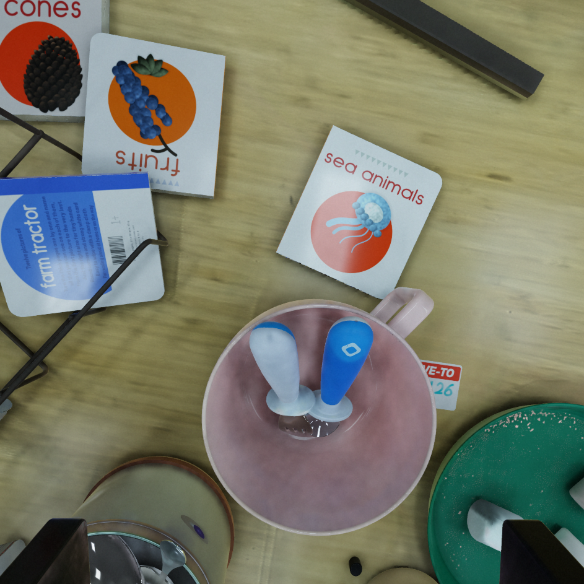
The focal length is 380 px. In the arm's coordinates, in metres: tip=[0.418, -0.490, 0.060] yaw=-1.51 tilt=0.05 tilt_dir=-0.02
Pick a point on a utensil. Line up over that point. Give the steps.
Utensil: pixel (285, 376)
Spot straight below the gripper: (287, 381)
Error right in the image ≈ -0.001 m
Error up in the image ≈ 0.004 m
Image right, in the arm's axes = (cos(yaw), sin(yaw)) = (cos(-1.51), sin(-1.51)) = (0.061, -0.998)
Image up, in the arm's axes = (-sin(yaw), cos(yaw)) = (0.998, 0.061)
Move = error right × image right + error up × image up = -0.001 × (0.061, -0.998) + 0.004 × (0.998, 0.061) = (0.004, 0.001) m
Target = tip + move = (0.418, -0.490) + (0.004, 0.001) = (0.422, -0.489) m
Length of the move = √(0.004² + 0.001²) = 0.004 m
Lined up before the move (within 0.02 m)? 0.004 < 0.02, so yes
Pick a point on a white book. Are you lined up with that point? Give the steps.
White book: pixel (355, 205)
Spot straight below the gripper: (287, 381)
Error right in the image ≈ 0.050 m
Error up in the image ≈ 0.108 m
Image right, in the arm's axes = (cos(yaw), sin(yaw)) = (cos(-1.51), sin(-1.51)) = (0.061, -0.998)
Image up, in the arm's axes = (-sin(yaw), cos(yaw)) = (0.998, 0.061)
Move = error right × image right + error up × image up = 0.050 × (0.061, -0.998) + 0.108 × (0.998, 0.061) = (0.111, -0.043) m
Target = tip + move = (0.418, -0.490) + (0.111, -0.043) = (0.529, -0.533) m
Length of the move = √(0.111² + (-0.043)²) = 0.119 m
Lined up (within 0.02 m)? 0.119 ≥ 0.02, so no
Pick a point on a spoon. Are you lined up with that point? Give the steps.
Spoon: pixel (340, 376)
Spot straight below the gripper: (287, 381)
Error right in the image ≈ 0.030 m
Error up in the image ≈ 0.002 m
Image right, in the arm's axes = (cos(yaw), sin(yaw)) = (cos(-1.51), sin(-1.51)) = (0.061, -0.998)
Image up, in the arm's axes = (-sin(yaw), cos(yaw)) = (0.998, 0.061)
Move = error right × image right + error up × image up = 0.030 × (0.061, -0.998) + 0.002 × (0.998, 0.061) = (0.004, -0.030) m
Target = tip + move = (0.418, -0.490) + (0.004, -0.030) = (0.422, -0.520) m
Length of the move = √(0.004² + (-0.030)²) = 0.030 m
Lined up (within 0.02 m)? 0.030 ≥ 0.02, so no
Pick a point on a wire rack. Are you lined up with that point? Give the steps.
Wire rack: pixel (70, 322)
Spot straight below the gripper: (287, 381)
Error right in the image ≈ -0.134 m
Error up in the image ≈ 0.028 m
Image right, in the arm's axes = (cos(yaw), sin(yaw)) = (cos(-1.51), sin(-1.51)) = (0.061, -0.998)
Image up, in the arm's axes = (-sin(yaw), cos(yaw)) = (0.998, 0.061)
Move = error right × image right + error up × image up = -0.134 × (0.061, -0.998) + 0.028 × (0.998, 0.061) = (0.020, 0.135) m
Target = tip + move = (0.418, -0.490) + (0.020, 0.135) = (0.438, -0.355) m
Length of the move = √(0.020² + 0.135²) = 0.136 m
Lined up (within 0.02 m)? 0.136 ≥ 0.02, so no
